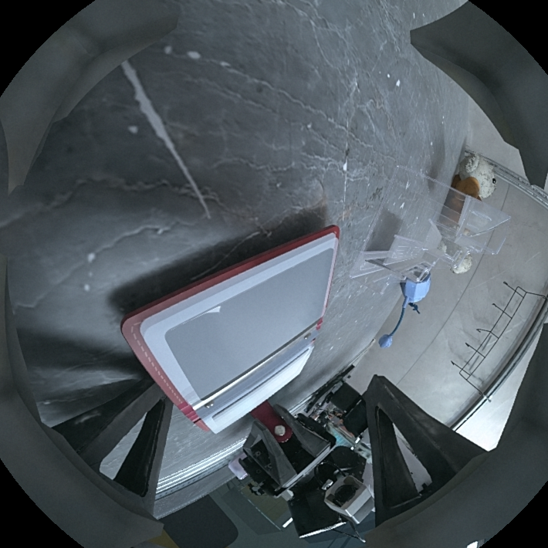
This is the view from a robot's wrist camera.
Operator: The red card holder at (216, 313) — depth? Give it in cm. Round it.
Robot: 8
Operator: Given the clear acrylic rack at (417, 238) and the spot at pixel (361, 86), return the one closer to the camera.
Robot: spot at pixel (361, 86)
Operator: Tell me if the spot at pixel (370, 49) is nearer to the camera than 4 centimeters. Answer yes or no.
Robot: no
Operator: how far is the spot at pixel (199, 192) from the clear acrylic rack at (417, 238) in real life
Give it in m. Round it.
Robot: 0.15
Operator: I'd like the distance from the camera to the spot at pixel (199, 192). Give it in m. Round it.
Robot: 0.06
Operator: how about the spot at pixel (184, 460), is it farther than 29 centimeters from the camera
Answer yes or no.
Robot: no
